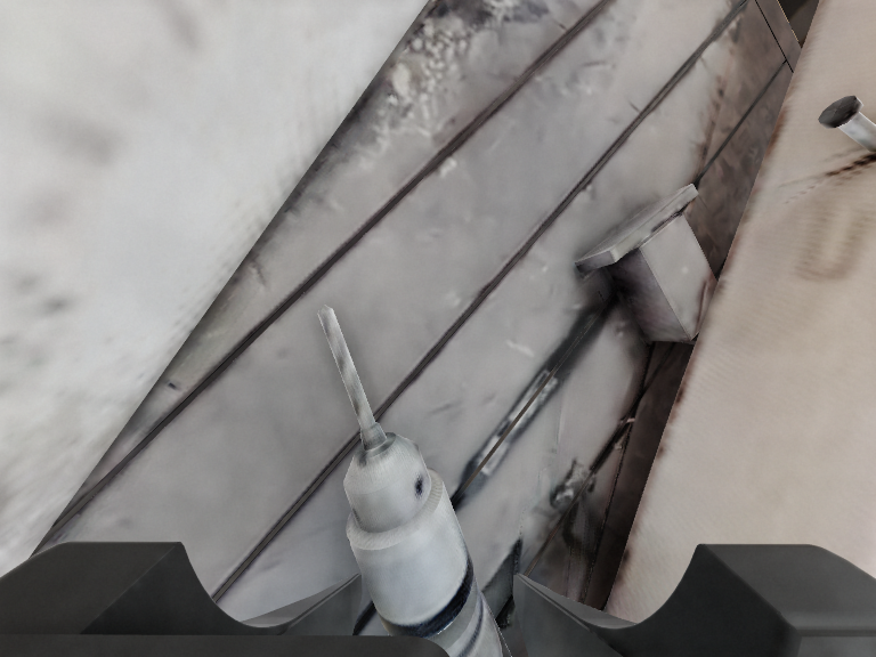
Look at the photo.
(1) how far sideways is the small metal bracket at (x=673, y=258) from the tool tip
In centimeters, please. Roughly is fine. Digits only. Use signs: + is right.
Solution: 14
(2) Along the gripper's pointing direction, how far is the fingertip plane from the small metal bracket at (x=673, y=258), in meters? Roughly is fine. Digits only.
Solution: 0.06
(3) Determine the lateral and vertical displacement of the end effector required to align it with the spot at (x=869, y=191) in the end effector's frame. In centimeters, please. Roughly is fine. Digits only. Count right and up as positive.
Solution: 20, 18
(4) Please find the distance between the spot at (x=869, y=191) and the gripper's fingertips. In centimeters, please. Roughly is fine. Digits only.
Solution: 26
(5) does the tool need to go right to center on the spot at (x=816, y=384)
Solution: yes
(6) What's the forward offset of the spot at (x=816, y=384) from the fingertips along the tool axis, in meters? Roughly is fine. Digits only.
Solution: 0.01
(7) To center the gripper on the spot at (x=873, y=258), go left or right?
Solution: right
